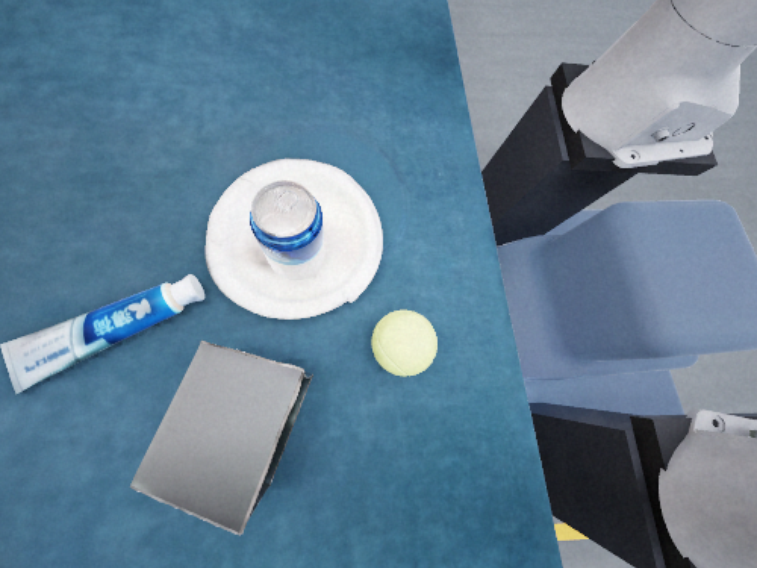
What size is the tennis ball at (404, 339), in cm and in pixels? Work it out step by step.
True size ~ 6.2 cm
Edge pixels: (404, 310), (404, 375)
Size in pixels = 375 - 310 = 65 px
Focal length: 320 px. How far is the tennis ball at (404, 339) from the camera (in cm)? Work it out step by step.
Depth = focal length * true size / size in pixels = 320 * 6.2 / 65 = 30.5 cm
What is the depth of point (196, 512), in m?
0.216
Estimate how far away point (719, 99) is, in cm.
37.6
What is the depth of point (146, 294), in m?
0.318
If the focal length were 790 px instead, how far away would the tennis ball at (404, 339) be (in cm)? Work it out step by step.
Depth = focal length * true size / size in pixels = 790 * 6.2 / 65 = 75.4 cm
